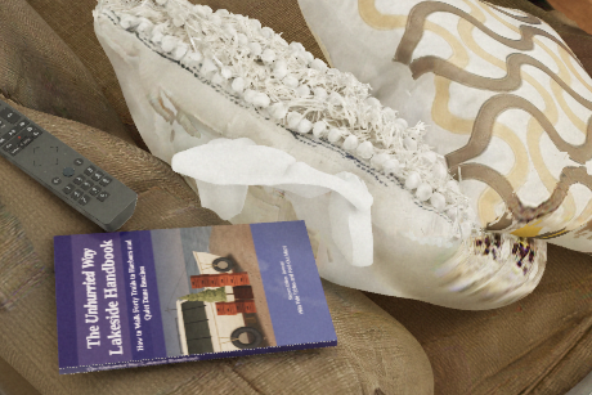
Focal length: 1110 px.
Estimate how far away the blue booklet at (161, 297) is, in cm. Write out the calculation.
True size ~ 22.7 cm
Opposite edges: (56, 305), (321, 286)
Size in pixels = sqrt((321 - 56)**2 + (305 - 286)**2) = 266 px
Distance = focal length * true size / size in pixels = 1110 * 22.7 / 266 = 94.7 cm
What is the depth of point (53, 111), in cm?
125.5
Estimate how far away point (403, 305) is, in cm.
142.6
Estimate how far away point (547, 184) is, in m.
1.195
